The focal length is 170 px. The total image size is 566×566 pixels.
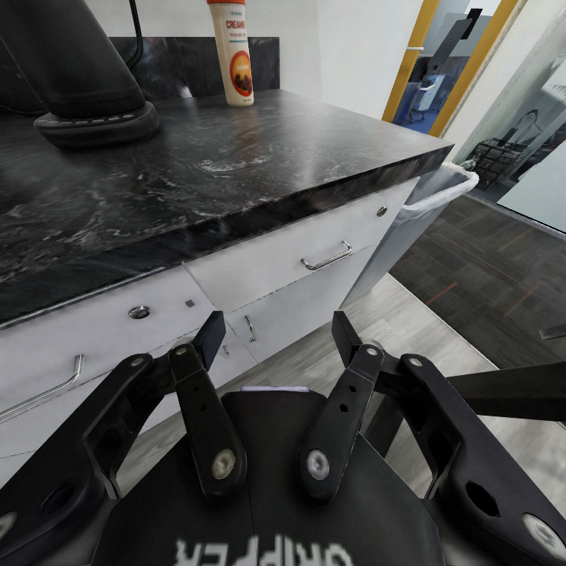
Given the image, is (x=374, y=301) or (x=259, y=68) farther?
(x=374, y=301)

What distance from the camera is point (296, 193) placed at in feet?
0.635

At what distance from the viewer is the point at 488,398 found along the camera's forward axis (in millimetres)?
369

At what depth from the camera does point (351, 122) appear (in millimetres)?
347

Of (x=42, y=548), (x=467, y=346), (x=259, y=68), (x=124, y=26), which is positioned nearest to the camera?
(x=42, y=548)

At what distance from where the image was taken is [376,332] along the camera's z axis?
968 mm

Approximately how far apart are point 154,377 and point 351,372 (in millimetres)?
92

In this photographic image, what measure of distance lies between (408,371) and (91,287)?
0.252 m

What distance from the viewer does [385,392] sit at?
8.6cm

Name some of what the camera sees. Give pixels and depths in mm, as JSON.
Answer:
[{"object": "creamer bottle", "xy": [227, 13], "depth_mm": 318}, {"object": "black kettle", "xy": [100, 86], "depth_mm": 245}, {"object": "white cabinet door", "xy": [318, 289], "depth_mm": 482}]

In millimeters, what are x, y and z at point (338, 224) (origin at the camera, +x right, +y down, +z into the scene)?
(99, -104, 298)

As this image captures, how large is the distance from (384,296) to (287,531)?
1256 mm

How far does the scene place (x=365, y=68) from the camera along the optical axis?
66.8cm

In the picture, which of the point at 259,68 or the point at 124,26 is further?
the point at 259,68

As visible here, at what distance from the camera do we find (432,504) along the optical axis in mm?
47

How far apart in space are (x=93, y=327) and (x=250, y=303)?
0.216m

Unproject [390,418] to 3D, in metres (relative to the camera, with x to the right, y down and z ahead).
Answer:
(0.429, 0.544, 0.670)

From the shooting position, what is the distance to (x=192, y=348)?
0.089m
